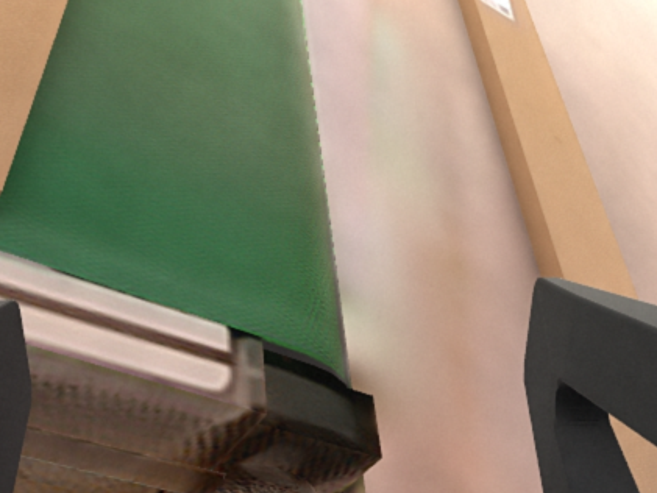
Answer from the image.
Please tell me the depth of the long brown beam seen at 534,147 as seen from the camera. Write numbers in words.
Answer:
seven hundred ninety-one millimetres
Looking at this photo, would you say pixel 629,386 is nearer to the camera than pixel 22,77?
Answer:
yes
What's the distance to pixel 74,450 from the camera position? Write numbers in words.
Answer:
four hundred twenty-seven millimetres
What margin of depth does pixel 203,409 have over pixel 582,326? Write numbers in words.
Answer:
three hundred twenty-eight millimetres
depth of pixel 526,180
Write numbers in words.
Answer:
seven hundred fifty-nine millimetres
